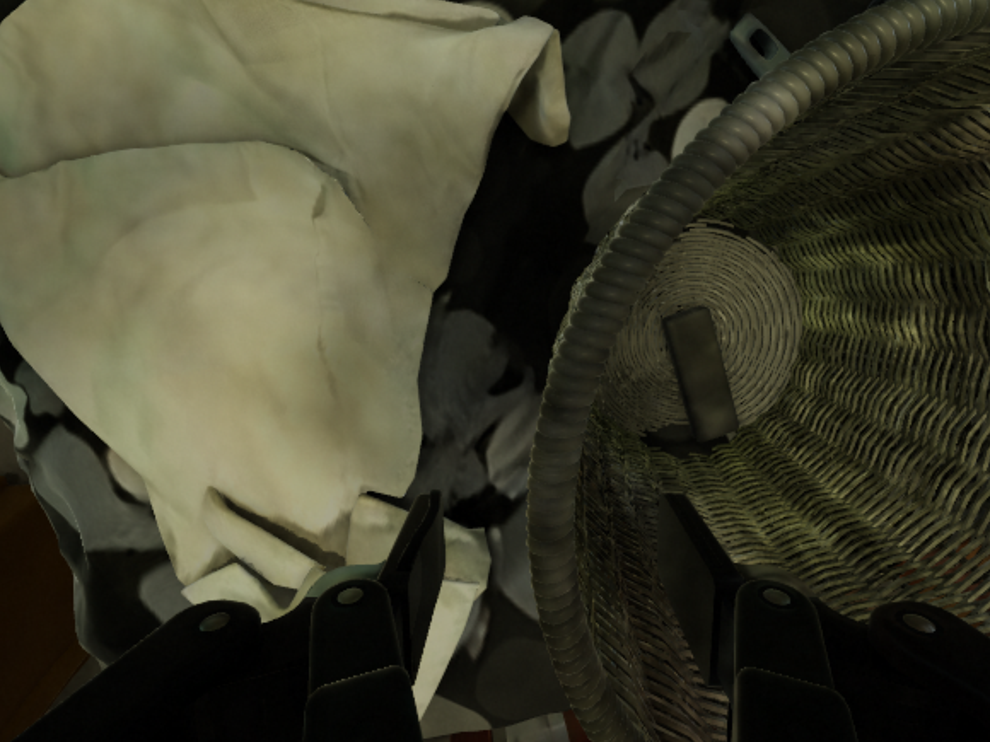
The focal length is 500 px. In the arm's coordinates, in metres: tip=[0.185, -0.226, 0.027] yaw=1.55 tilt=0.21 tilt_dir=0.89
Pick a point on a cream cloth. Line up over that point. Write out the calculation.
Cream cloth: pixel (302, 130)
Spot straight below the gripper: (546, 511)
Offset right in the picture ~ -0.104 m
Offset up in the picture ~ 0.120 m
Picture right, in the arm's axes = (cos(yaw), sin(yaw)) = (cos(1.55), sin(1.55)) = (0.021, 1.000)
Picture up, in the arm's axes = (-sin(yaw), cos(yaw)) = (-1.000, 0.021)
Move = offset right * picture right + offset up * picture up = -0.104 * (0.021, 1.000) + 0.120 * (-1.000, 0.021) = (-0.122, -0.101) m
Target = tip + move = (0.185, -0.226) + (-0.122, -0.101) = (0.063, -0.327) m
Distance to move = sqrt((-0.122)**2 + (-0.101)**2) = 0.158 m
Lined up before moving (within 0.02 m)? 0.158 >= 0.02, so no
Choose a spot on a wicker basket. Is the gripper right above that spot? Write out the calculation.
Wicker basket: pixel (594, 498)
Spot straight below the gripper: (546, 511)
Offset right in the picture ~ 0.047 m
Offset up in the picture ~ -0.070 m (measured in the arm's xy plane; from this camera angle, the point appears above the landing spot)
Picture right, in the arm's axes = (cos(yaw), sin(yaw)) = (cos(1.55), sin(1.55)) = (0.021, 1.000)
Picture up, in the arm's axes = (-sin(yaw), cos(yaw)) = (-1.000, 0.021)
Move = offset right * picture right + offset up * picture up = 0.047 * (0.021, 1.000) + (-0.070) * (-1.000, 0.021) = (0.071, 0.046) m
Target = tip + move = (0.185, -0.226) + (0.071, 0.046) = (0.256, -0.180) m
Distance to move = sqrt(0.071**2 + 0.046**2) = 0.085 m
Lined up (within 0.02 m)? 0.085 >= 0.02, so no
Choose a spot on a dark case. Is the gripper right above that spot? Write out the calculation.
Dark case: pixel (710, 384)
Spot straight below the gripper: (546, 511)
Offset right in the picture ~ 0.170 m
Offset up in the picture ~ -0.053 m (measured in the arm's xy plane; from this camera angle, the point appears above the landing spot)
Picture right, in the arm's axes = (cos(yaw), sin(yaw)) = (cos(1.55), sin(1.55)) = (0.021, 1.000)
Picture up, in the arm's axes = (-sin(yaw), cos(yaw)) = (-1.000, 0.021)
Move = offset right * picture right + offset up * picture up = 0.170 * (0.021, 1.000) + (-0.053) * (-1.000, 0.021) = (0.057, 0.169) m
Target = tip + move = (0.185, -0.226) + (0.057, 0.169) = (0.242, -0.057) m
Distance to move = sqrt(0.057**2 + 0.169**2) = 0.178 m
Lined up (within 0.02 m)? 0.178 >= 0.02, so no
